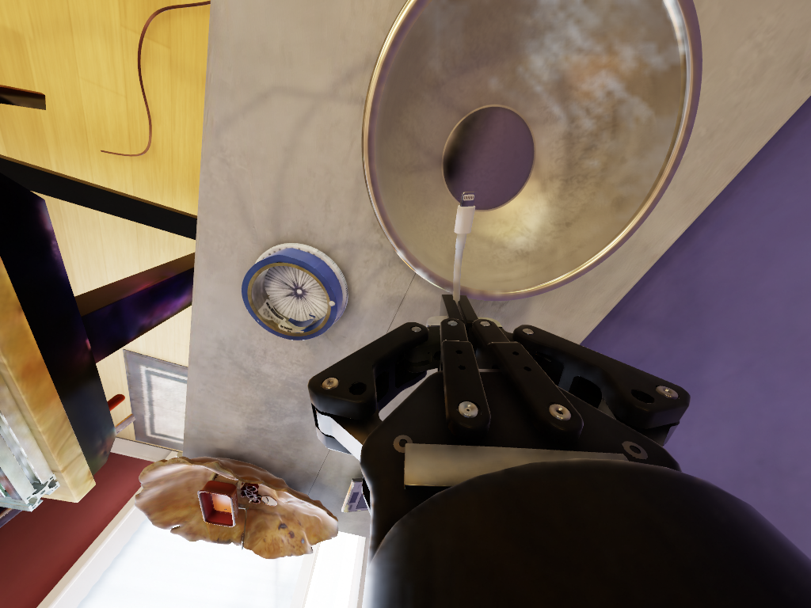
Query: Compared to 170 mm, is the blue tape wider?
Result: Nope
